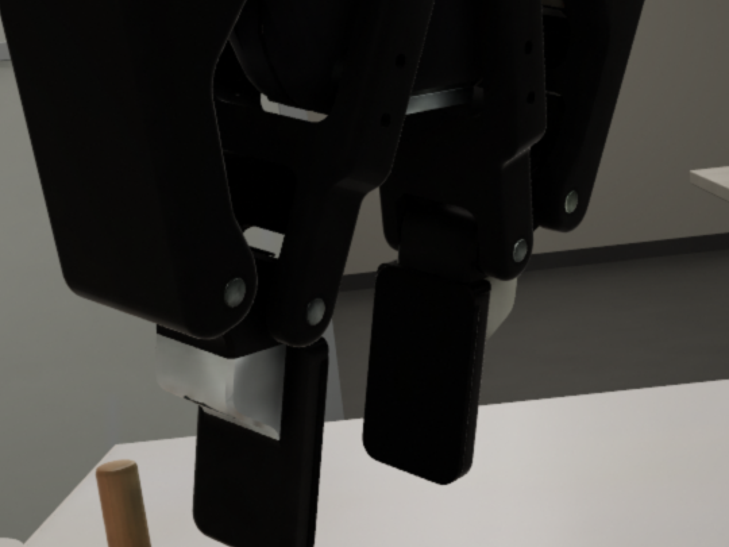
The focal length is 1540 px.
[request] What depth does the camera see pixel <132, 205> at, in centimeters? Answer in a sentence.
[reply] Seen from the camera, pixel <132, 205> lies at a depth of 20.6 cm.
[request] Are the camera and pixel <14, 470> separated by more than 74 cm?
[reply] yes
[request] What's the z-distance of pixel <213, 216> from the camera, in centimeters? Answer in a sentence.
[reply] The camera is separated from pixel <213, 216> by 20.8 cm.
[request] Which is nearer to the camera, would you say: pixel <515, 120> or pixel <165, 424>? Answer in a sentence.
[reply] Pixel <515, 120> and pixel <165, 424> differ in depth, and the closer of them is pixel <515, 120>.
